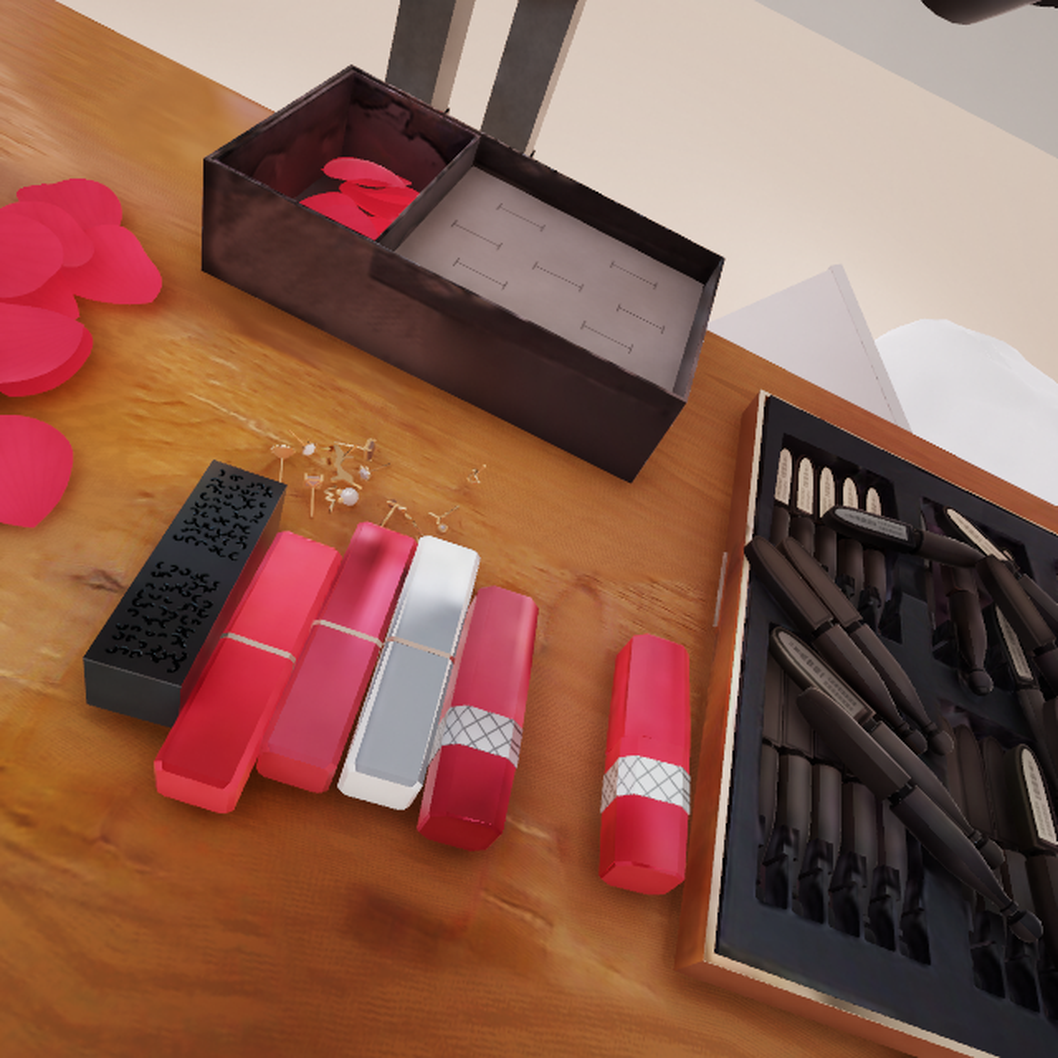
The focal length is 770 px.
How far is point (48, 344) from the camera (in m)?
0.254
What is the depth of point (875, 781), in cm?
24.7
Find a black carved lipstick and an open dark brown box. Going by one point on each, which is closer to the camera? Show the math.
Black carved lipstick: pixel (212, 523), depth ≈ 21.6 cm
Open dark brown box: pixel (425, 338), depth ≈ 29.9 cm
Compare the depths: 21.6 < 29.9
Closer: black carved lipstick
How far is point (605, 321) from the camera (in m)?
0.326
